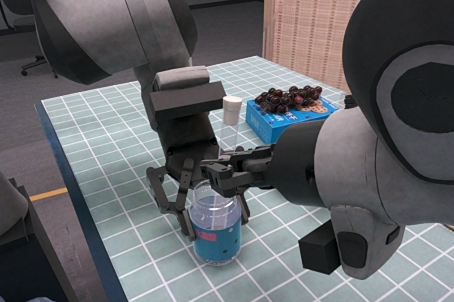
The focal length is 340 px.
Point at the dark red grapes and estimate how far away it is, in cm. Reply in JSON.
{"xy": [279, 104], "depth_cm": 68.2}
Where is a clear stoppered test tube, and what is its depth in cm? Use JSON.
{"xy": [228, 134], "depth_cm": 36.7}
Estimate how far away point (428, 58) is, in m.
0.124
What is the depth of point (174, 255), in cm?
45.7
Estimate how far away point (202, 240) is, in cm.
41.6
